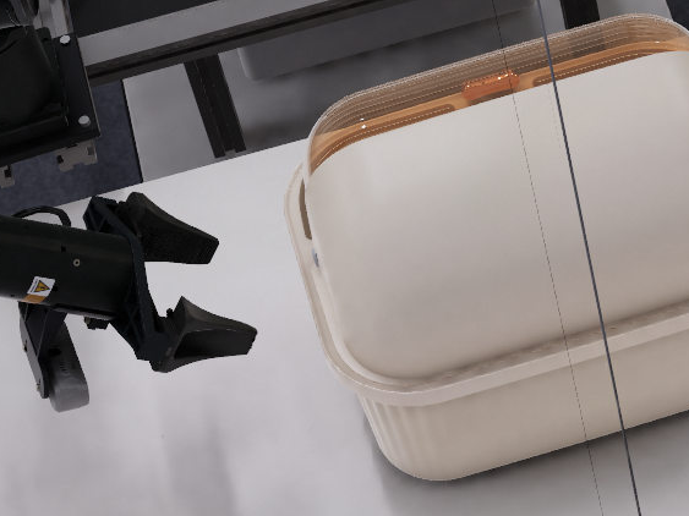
Operator: I'm trying to figure out if the point at column 176, row 215 or the point at column 391, row 301 is closer to the camera. Which?
A. the point at column 176, row 215
B. the point at column 391, row 301
Robot: B
Operator: I want to know how far the point at column 197, row 456 is from the point at column 648, row 336.
A. 65 cm
B. 38 cm
Robot: B
Operator: Could you work out the distance between the point at column 176, row 215 and the point at column 313, row 347?
A. 12 cm
B. 18 cm
C. 27 cm
Robot: B
Operator: Let me know the depth of the point at column 585, row 119.
A. 450 cm
B. 227 cm
C. 1766 cm
D. 891 cm
Robot: B
Operator: distance from camera to the point at column 648, row 336?
A. 425 cm
B. 125 cm
C. 68 cm
D. 230 cm
Robot: D
Operator: What depth does the camera see the point at column 197, row 456 at?
A. 475 cm
B. 247 cm
Robot: B
Operator: distance from camera to the point at column 645, row 278?
A. 228 cm
B. 89 cm
C. 56 cm
D. 143 cm
Robot: A
Operator: the camera and the point at column 313, row 347 more than 480 cm apart?
A. No
B. Yes
Robot: A
